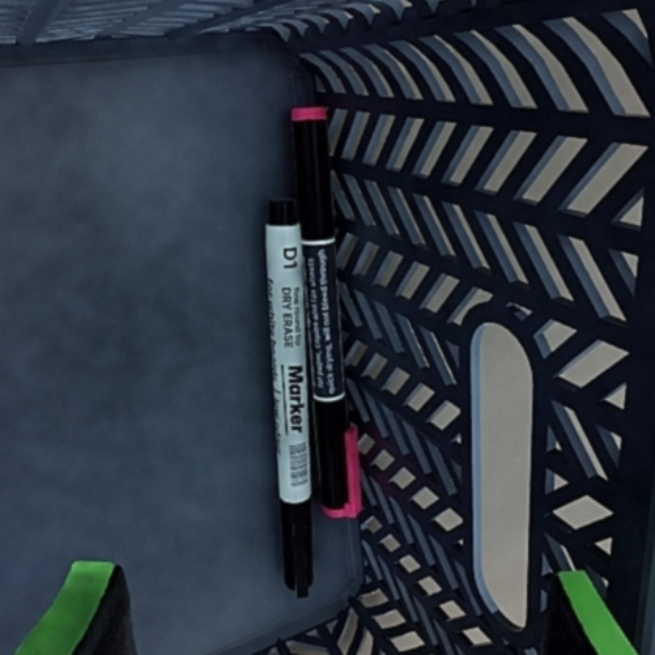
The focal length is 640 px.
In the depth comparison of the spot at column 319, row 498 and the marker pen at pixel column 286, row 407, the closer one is the marker pen at pixel column 286, row 407.
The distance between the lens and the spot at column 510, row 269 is thirteen centimetres.
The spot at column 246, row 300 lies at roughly twenty centimetres from the camera.
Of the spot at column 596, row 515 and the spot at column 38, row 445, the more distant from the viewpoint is the spot at column 596, row 515.
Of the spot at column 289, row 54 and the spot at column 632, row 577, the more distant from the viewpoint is the spot at column 289, row 54.
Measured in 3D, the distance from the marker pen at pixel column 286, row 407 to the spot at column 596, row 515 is twenty centimetres.
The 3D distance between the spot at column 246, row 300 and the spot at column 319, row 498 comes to eight centimetres.
